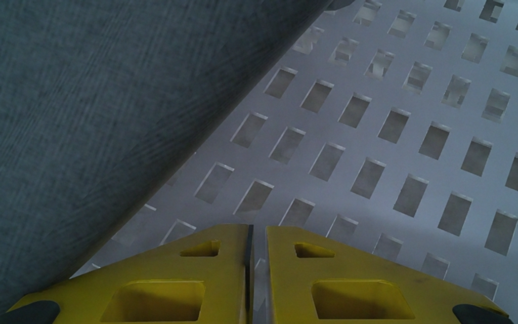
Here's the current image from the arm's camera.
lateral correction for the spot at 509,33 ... Right: 6.3 cm.
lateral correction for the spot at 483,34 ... Right: 5.7 cm.
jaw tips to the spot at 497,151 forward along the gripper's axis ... 3.5 cm.
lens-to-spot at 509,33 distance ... 15.1 cm.
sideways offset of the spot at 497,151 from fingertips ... Right: 5.2 cm.
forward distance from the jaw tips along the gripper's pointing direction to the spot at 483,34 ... 6.9 cm.
